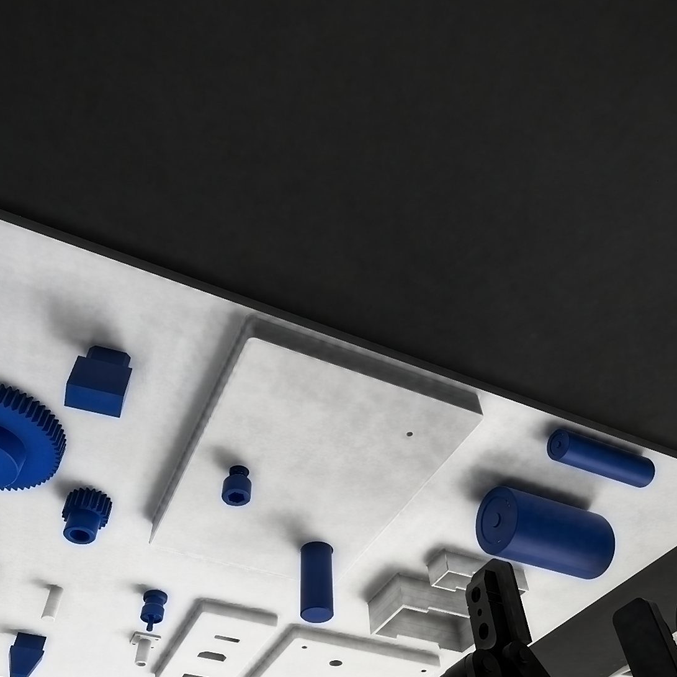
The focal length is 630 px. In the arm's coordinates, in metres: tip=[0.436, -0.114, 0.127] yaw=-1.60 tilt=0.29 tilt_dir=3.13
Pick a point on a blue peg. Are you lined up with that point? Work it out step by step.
Blue peg: at (314, 599)
Going straight down, the gripper lands at: (315, 103)
Offset right in the image ~ 0.000 m
Offset up in the image ~ -0.210 m
Image right, in the arm's axes = (cos(yaw), sin(yaw)) = (cos(-1.60), sin(-1.60)) = (-0.029, -1.000)
Image up, in the arm's axes = (-sin(yaw), cos(yaw)) = (1.000, -0.029)
Move = offset right * image right + offset up * image up = 0.000 * (-0.029, -1.000) + (-0.210) * (1.000, -0.029) = (-0.210, 0.006) m
Goal = tip + move = (0.436, -0.114) + (-0.210, 0.006) = (0.226, -0.108) m
Length of the move = sqrt((-0.210)**2 + 0.006**2) = 0.210 m
Lined up (within 0.02 m)? 0.210 >= 0.02, so no
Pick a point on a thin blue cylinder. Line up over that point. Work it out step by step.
Thin blue cylinder: at (615, 463)
Going straight down, the gripper lands at: (315, 103)
Offset right in the image ~ 0.135 m
Offset up in the image ~ -0.149 m
Image right, in the arm's axes = (cos(yaw), sin(yaw)) = (cos(-1.60), sin(-1.60)) = (-0.029, -1.000)
Image up, in the arm's axes = (-sin(yaw), cos(yaw)) = (1.000, -0.029)
Move = offset right * image right + offset up * image up = 0.135 * (-0.029, -1.000) + (-0.149) * (1.000, -0.029) = (-0.153, -0.131) m
Goal = tip + move = (0.436, -0.114) + (-0.153, -0.131) = (0.283, -0.245) m
Length of the move = sqrt((-0.153)**2 + (-0.131)**2) = 0.201 m
Lined up before moving (within 0.02 m)? 0.201 >= 0.02, so no
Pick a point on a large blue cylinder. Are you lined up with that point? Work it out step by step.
Large blue cylinder: at (501, 523)
Going straight down, the gripper lands at: (315, 103)
Offset right in the image ~ 0.089 m
Offset up in the image ~ -0.184 m
Image right, in the arm's axes = (cos(yaw), sin(yaw)) = (cos(-1.60), sin(-1.60)) = (-0.029, -1.000)
Image up, in the arm's axes = (-sin(yaw), cos(yaw)) = (1.000, -0.029)
Move = offset right * image right + offset up * image up = 0.089 * (-0.029, -1.000) + (-0.184) * (1.000, -0.029) = (-0.187, -0.084) m
Goal = tip + move = (0.436, -0.114) + (-0.187, -0.084) = (0.249, -0.198) m
Length of the move = sqrt((-0.187)**2 + (-0.084)**2) = 0.205 m
Lined up (within 0.02 m)? 0.205 >= 0.02, so no
